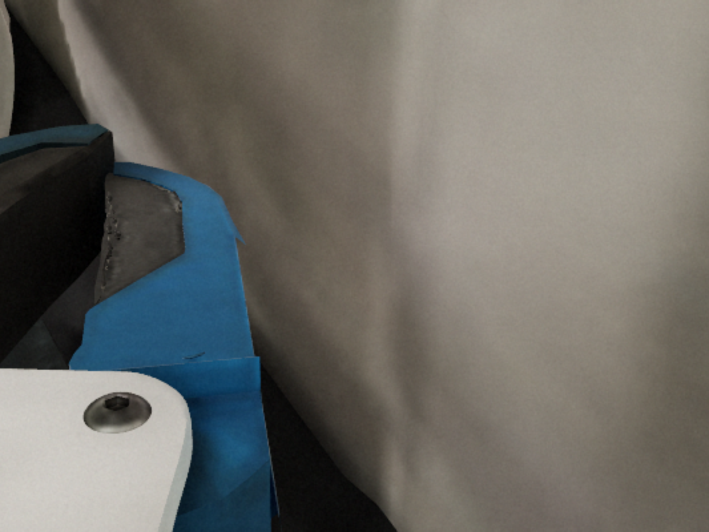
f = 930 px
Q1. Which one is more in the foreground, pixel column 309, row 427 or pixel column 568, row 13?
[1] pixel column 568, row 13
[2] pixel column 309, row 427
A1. [1] pixel column 568, row 13

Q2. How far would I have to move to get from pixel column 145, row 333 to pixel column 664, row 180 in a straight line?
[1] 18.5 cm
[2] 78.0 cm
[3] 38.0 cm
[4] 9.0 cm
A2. [4] 9.0 cm

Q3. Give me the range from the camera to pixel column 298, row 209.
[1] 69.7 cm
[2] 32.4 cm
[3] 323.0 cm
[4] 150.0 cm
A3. [2] 32.4 cm

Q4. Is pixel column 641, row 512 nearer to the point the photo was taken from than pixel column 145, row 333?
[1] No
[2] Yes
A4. [1] No

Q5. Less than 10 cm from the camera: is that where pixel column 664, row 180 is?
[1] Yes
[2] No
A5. [2] No

